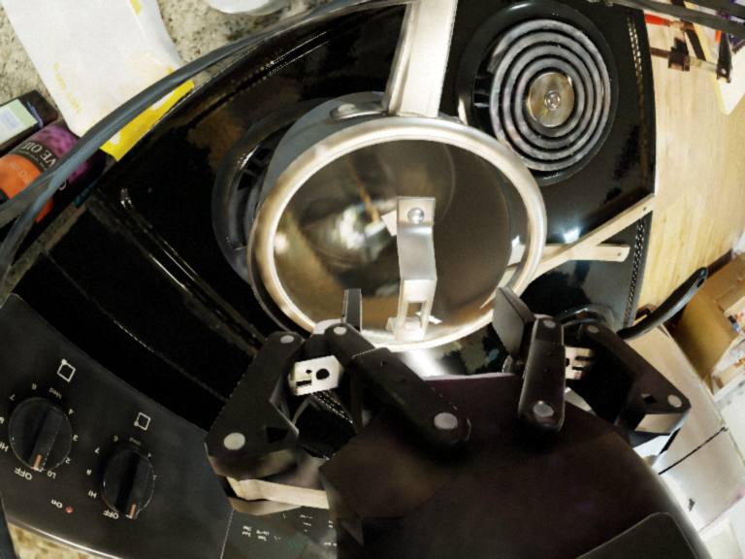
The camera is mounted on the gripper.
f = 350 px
In the left-right direction, the surface at x=509, y=49 is displaced from the claw by 8.6 centimeters to the right.
The side of the gripper that the wooden spoon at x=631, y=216 is on is the right.
Aiming the tool tip at the stove burner coil located at x=534, y=99 without moving forward requires 11.7 centimeters to the right and 12.8 centimeters up.
In the wrist view, the vertical jog that puts the tool tip in line with the wooden spoon is 2.0 centimeters up.
